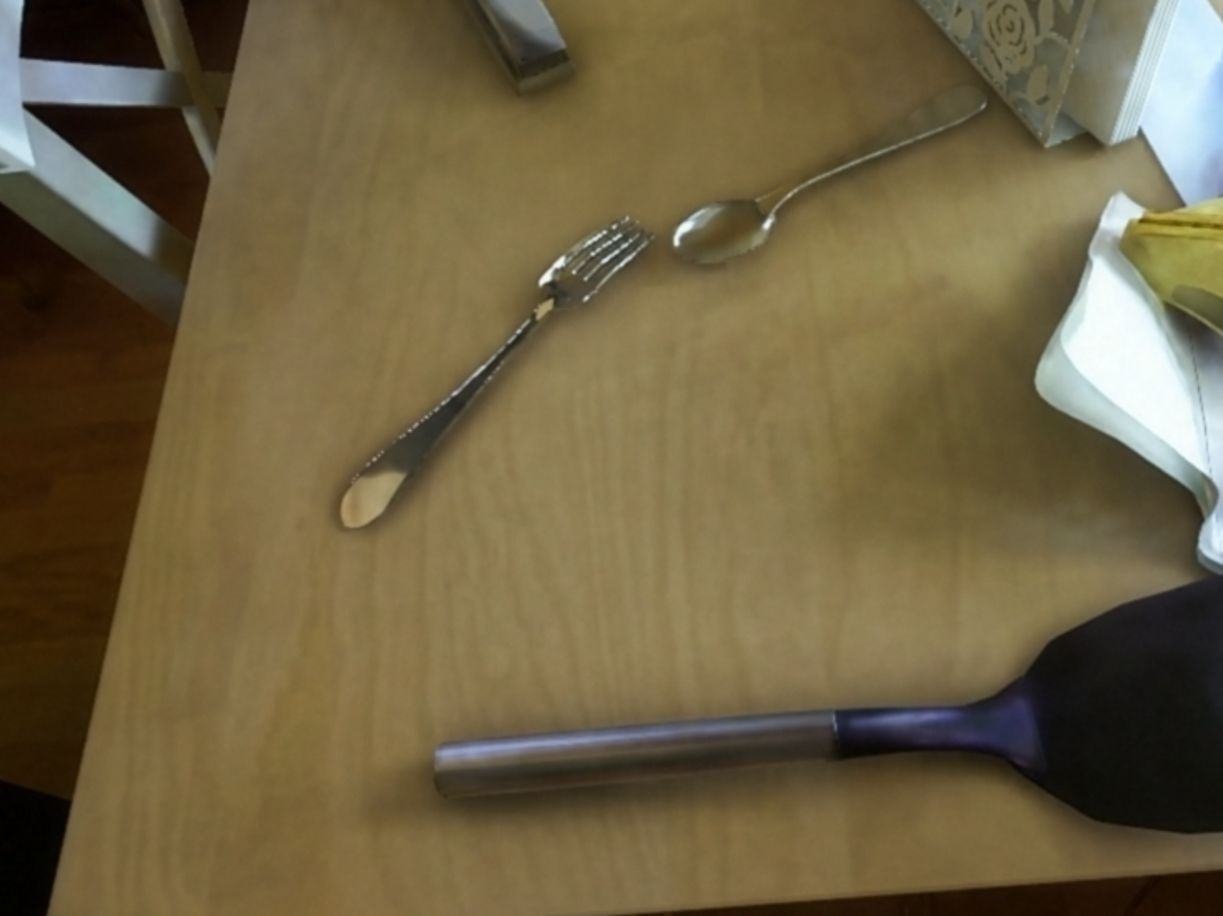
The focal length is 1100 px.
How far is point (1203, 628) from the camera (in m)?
0.426
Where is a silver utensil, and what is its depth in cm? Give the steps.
Location: (382, 482)
Edges: (341, 518), (631, 223)
Apparent span = √((631 - 341)² + (518 - 223)²) = 414 px
Physical span ≈ 20.5 cm
Depth = focal length × physical span / apparent span = 1100 × 20.5 / 414 = 54.5 cm
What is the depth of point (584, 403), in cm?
53.3
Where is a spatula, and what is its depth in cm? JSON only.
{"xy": [1217, 705], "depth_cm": 41.3}
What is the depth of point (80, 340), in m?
1.483
